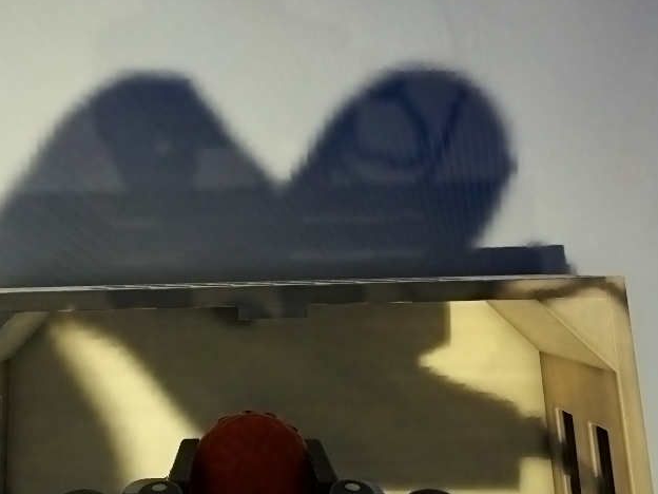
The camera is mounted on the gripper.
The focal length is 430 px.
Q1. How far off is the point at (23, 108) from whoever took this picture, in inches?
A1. 8.4 in

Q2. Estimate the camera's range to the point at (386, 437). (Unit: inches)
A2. 9.6 in

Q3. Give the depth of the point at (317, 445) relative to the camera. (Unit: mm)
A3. 160 mm

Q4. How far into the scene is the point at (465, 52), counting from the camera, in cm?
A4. 27.0 cm

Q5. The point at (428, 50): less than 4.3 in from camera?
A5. no

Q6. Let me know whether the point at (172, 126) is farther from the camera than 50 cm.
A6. no

